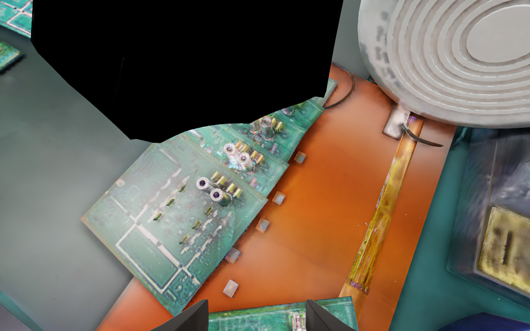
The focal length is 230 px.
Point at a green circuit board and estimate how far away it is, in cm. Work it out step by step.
Pixel: (137, 229)
Opposite edges: (127, 268), (225, 166)
Apparent size = √((225 - 127)² + (268 - 166)²) = 141 px
Real size ≈ 12.3 cm
Distance = focal length × real size / apparent size = 230 × 12.3 / 141 = 20.1 cm
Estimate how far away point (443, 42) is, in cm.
17.4
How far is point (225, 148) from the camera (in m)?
0.20
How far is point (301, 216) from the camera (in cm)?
22.0
